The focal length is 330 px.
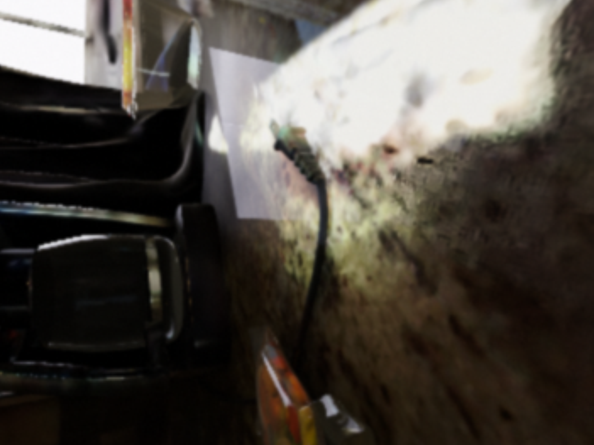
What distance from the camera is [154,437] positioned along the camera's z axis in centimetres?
44.6

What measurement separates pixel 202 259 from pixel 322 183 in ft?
0.737

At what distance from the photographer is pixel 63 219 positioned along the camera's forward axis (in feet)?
1.171

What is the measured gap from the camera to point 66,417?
0.415 m

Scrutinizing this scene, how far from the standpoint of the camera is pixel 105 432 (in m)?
0.425

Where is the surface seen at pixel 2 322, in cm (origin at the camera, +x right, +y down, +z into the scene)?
(-27.4, 9.3, 28.2)

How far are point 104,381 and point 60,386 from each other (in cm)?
3.6

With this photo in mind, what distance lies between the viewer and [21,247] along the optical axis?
390mm

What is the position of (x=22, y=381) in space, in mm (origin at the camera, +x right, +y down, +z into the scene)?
(-229, 133, 248)

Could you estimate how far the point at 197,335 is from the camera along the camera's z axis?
32.3cm

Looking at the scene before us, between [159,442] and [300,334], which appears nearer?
[300,334]

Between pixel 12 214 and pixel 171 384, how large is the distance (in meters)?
0.327

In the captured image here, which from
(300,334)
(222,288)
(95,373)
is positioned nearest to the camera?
(300,334)

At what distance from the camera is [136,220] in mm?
392

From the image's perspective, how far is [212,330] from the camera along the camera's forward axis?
0.330 metres

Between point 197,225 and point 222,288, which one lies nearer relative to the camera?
point 222,288

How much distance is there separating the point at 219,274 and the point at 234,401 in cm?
13.4
